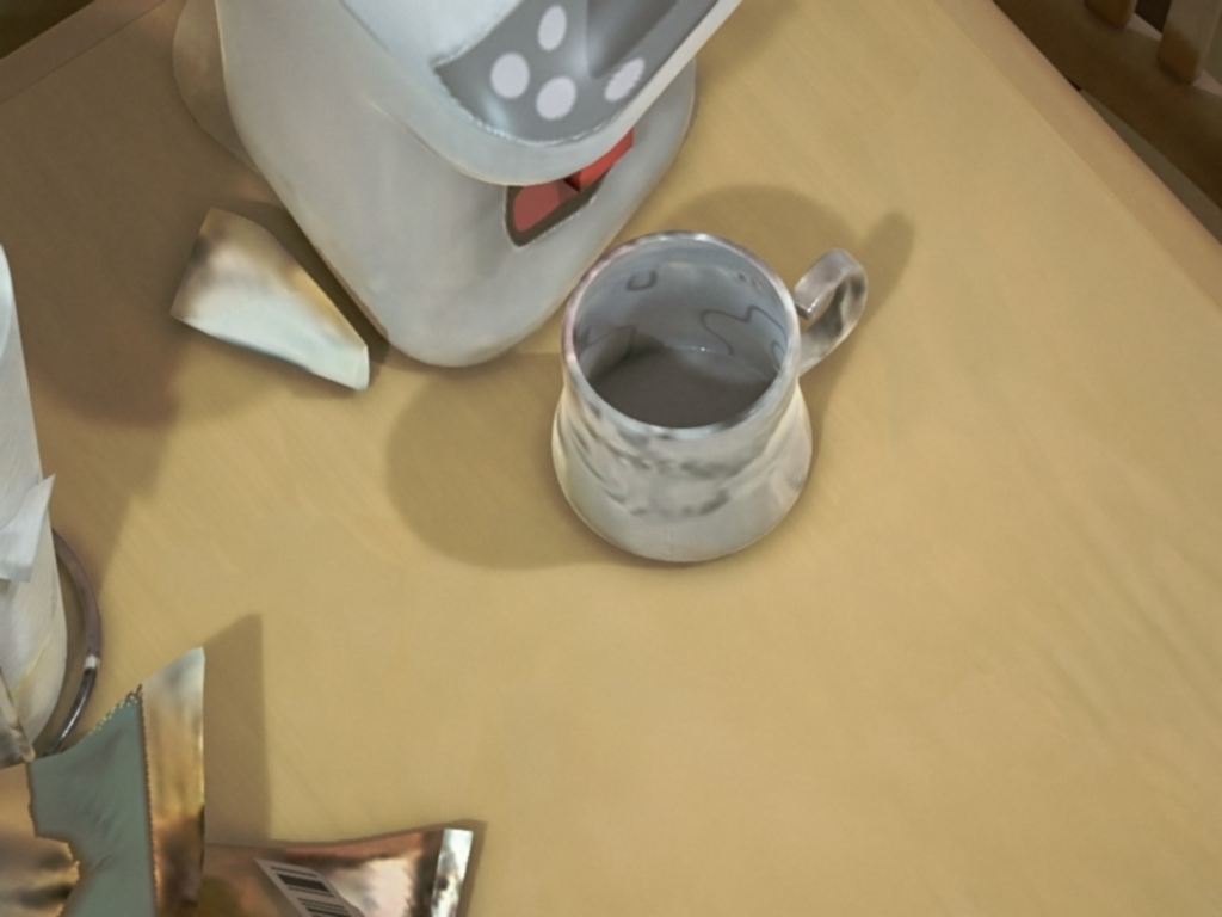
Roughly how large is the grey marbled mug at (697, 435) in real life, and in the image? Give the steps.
Actual span ≈ 13.6 cm
Edges: (682, 560), (723, 236)
Span in pixels = sqrt((723 - 682)^2 + (560 - 236)^2) = 327 px
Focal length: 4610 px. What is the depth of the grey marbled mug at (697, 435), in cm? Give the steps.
Depth = focal length * actual span / span in pixels = 4610 * 13.6 / 327 = 191.7 cm
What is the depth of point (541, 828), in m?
1.846
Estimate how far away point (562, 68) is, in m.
1.744
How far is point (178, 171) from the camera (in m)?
1.986
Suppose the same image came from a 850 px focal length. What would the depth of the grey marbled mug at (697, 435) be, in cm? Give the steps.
Depth = focal length * actual span / span in pixels = 850 * 13.6 / 327 = 35.4 cm
